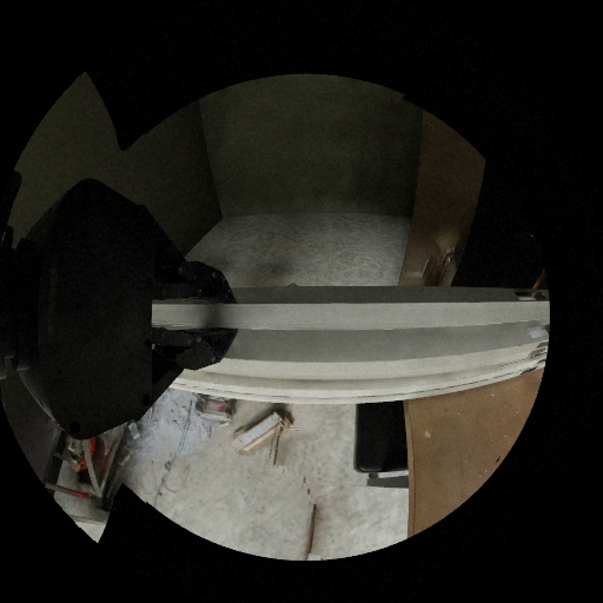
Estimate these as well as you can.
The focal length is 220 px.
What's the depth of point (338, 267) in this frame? Roughly 82.2 inches.
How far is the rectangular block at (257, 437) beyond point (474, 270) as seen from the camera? by 20.8 inches
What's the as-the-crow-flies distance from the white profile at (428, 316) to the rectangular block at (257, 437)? About 43.1 inches.
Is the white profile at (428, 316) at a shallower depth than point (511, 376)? Yes
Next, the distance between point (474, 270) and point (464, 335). About 13.6 inches, straight-line.
